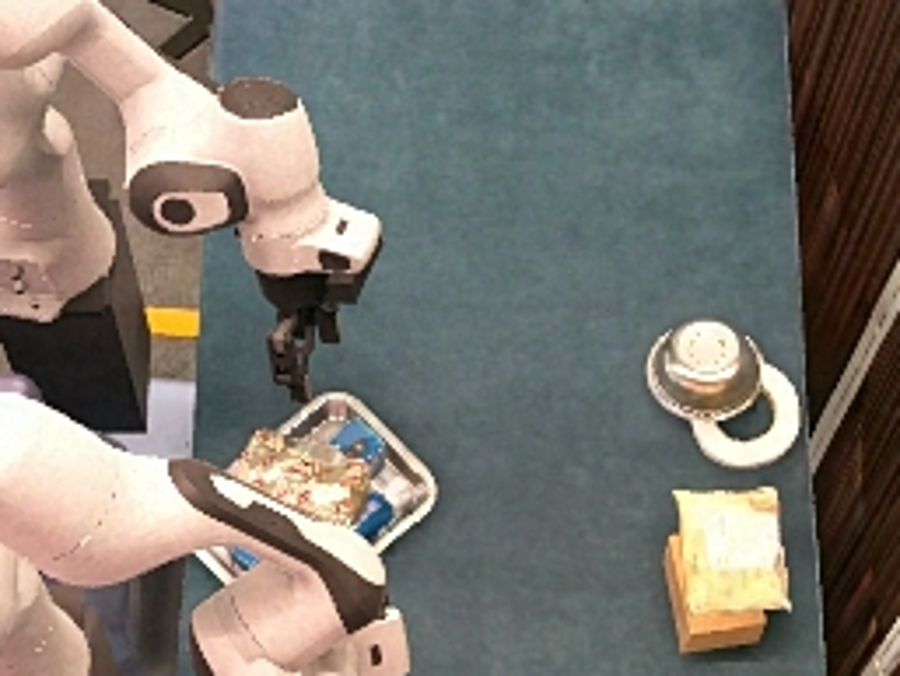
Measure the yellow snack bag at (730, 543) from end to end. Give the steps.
Real span ≈ 13.3 cm
Edge pixels: (725, 490), (738, 609)
Span in the image = √((738 − 725)² + (609 − 490)²) = 120 px
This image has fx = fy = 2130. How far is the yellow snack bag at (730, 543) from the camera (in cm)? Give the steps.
Distance from the camera = focal length × real span / span in the image = 2130 × 13.3 / 120 = 236.1 cm
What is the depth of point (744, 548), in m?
2.23
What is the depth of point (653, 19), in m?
2.57
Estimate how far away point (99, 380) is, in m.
2.57
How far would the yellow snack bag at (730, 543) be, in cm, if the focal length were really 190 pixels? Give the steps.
Distance from the camera = focal length × real span / span in the image = 190 × 13.3 / 120 = 21.1 cm
